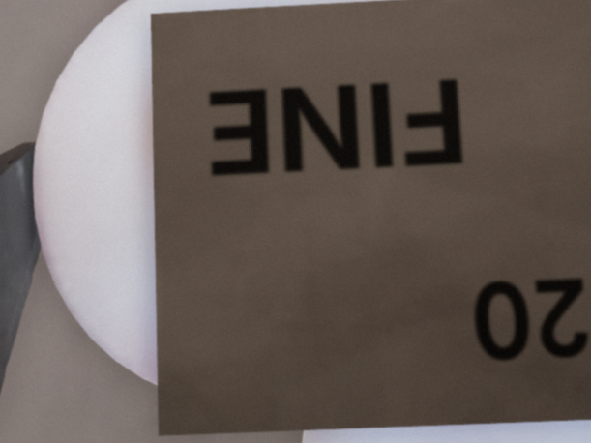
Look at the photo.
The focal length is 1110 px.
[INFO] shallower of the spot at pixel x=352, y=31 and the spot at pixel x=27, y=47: the spot at pixel x=352, y=31
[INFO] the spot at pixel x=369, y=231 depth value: 11.3 centimeters
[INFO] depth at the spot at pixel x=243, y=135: 11.5 centimeters
